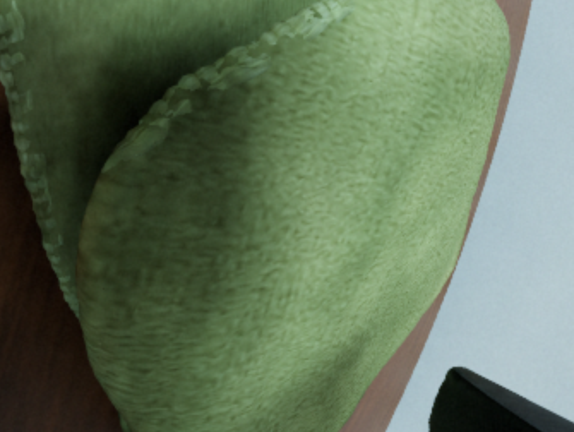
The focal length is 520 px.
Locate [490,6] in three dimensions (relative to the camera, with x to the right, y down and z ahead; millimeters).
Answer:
(46, -47, 104)

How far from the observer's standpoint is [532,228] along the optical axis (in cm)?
26.5

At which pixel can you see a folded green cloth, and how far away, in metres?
[285,88], 0.076 metres

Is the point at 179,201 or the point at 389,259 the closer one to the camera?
the point at 179,201

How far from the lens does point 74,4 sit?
5.7 cm

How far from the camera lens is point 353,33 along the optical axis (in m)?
0.082

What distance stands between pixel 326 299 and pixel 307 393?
27 mm

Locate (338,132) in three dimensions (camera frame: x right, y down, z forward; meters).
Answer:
(0.009, -0.014, 0.087)

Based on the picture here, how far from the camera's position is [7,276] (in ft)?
0.291

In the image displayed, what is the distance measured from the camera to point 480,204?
28.5 centimetres

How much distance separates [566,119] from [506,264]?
0.090 meters

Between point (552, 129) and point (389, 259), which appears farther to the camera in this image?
point (552, 129)

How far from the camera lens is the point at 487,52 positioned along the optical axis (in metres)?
0.107

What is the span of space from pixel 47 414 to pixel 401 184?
3.72 inches

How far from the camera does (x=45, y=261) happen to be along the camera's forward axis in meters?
0.095

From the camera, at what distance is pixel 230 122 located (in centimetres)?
7.3

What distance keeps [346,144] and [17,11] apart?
5.7cm

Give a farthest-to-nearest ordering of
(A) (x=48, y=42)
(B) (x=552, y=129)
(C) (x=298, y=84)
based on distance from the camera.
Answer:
(B) (x=552, y=129), (C) (x=298, y=84), (A) (x=48, y=42)
